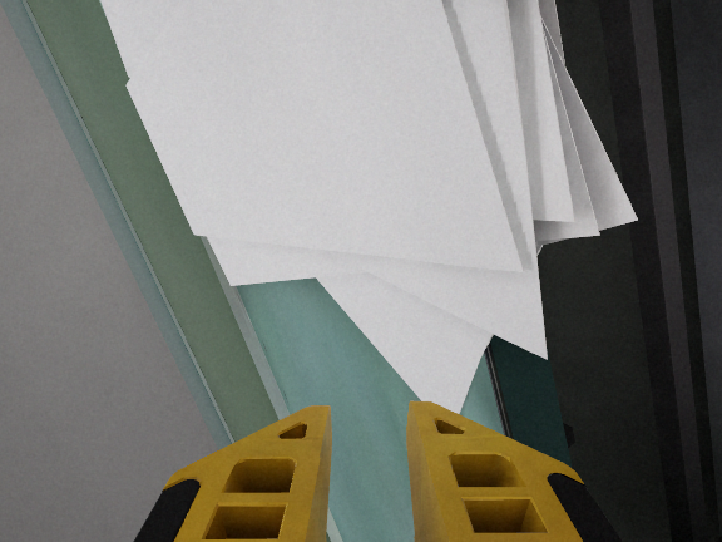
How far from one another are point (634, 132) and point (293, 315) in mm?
539

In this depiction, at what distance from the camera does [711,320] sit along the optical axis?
1.005 meters

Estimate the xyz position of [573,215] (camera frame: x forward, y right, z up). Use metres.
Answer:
(0.140, 0.051, 0.013)

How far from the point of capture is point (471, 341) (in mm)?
202

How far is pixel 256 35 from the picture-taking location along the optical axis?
219 mm

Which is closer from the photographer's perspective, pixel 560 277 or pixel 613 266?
pixel 613 266

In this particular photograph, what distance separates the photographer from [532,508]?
0.094 meters

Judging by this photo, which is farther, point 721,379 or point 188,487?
point 721,379

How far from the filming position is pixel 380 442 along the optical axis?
0.336 m

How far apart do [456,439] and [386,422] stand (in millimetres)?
208

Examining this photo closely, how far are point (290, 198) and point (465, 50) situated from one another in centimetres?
13.9

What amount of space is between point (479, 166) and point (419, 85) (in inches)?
1.05

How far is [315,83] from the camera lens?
198mm

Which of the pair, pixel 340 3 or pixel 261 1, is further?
pixel 261 1

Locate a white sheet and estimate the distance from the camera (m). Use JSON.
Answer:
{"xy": [371, 136], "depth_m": 0.183}

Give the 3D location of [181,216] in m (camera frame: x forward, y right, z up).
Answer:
(0.529, -0.163, 0.049)

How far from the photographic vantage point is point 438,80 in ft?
0.477

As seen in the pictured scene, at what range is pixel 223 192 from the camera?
0.348 m
